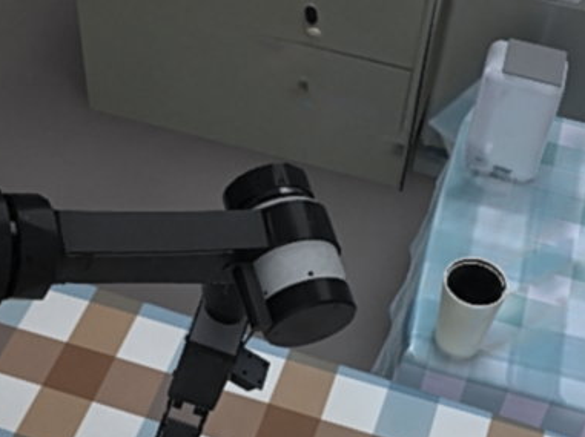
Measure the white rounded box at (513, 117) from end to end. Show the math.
Actual size: about 21.4 cm
Edges: (499, 179), (532, 44)
Size in the image = sqrt((532 - 499)^2 + (179 - 44)^2) = 139 px
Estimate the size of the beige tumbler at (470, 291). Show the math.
Actual size: about 13.8 cm
Edges: (441, 350), (487, 260)
Size in the image = sqrt((487 - 441)^2 + (350 - 260)^2) = 101 px
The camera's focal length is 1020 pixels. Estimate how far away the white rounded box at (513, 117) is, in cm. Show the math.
Depth = focal length * actual size / size in the image = 1020 * 21.4 / 139 = 157.0 cm
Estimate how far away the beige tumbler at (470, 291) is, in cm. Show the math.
Depth = focal length * actual size / size in the image = 1020 * 13.8 / 101 = 139.4 cm
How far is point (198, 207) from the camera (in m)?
1.970
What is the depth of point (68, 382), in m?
1.182
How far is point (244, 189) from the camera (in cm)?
63.6
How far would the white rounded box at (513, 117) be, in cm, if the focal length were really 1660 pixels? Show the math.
Depth = focal length * actual size / size in the image = 1660 * 21.4 / 139 = 255.6 cm
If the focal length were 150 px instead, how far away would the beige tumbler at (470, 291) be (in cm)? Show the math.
Depth = focal length * actual size / size in the image = 150 * 13.8 / 101 = 20.5 cm
